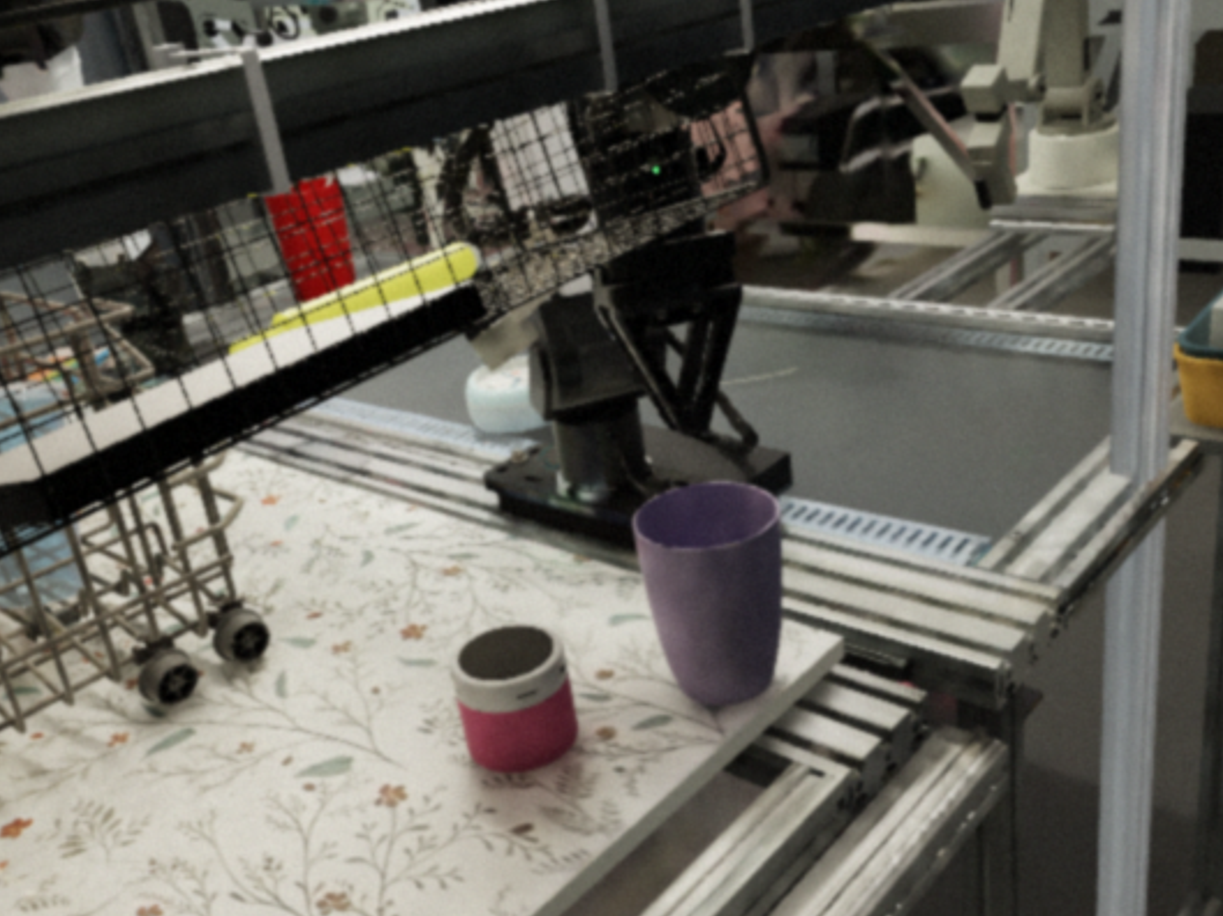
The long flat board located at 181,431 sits 0.307 m from the camera.
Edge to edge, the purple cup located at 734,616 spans 0.071 m.
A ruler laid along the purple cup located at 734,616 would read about 0.121 m.
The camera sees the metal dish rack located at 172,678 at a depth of 0.747 m.
